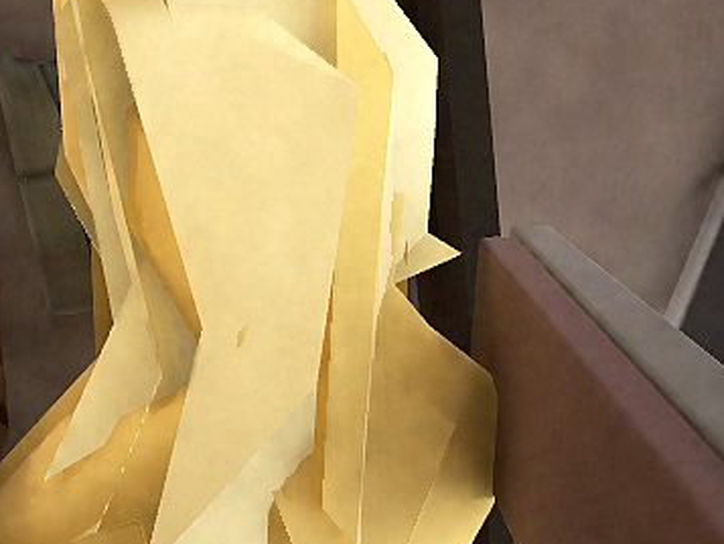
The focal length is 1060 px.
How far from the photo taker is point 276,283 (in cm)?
7.5

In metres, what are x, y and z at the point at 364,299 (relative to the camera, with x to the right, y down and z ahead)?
(0.000, 0.002, 0.078)

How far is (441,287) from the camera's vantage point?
158 mm

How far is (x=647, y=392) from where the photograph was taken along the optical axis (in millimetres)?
63

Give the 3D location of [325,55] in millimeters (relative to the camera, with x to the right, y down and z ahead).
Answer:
(-3, -16, 84)

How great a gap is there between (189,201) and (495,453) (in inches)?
1.33

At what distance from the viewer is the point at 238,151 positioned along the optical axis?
0.253 ft

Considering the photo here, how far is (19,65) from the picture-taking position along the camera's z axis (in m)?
0.252

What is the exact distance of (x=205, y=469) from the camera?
2.83 inches

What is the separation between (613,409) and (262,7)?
1.64 inches

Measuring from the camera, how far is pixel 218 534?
7.2cm

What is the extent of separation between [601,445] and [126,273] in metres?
0.037

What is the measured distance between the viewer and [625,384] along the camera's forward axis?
0.211 ft

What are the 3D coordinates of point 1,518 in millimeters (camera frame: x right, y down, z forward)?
(-27, 18, 76)

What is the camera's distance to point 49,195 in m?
0.252

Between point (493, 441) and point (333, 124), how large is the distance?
0.030 metres
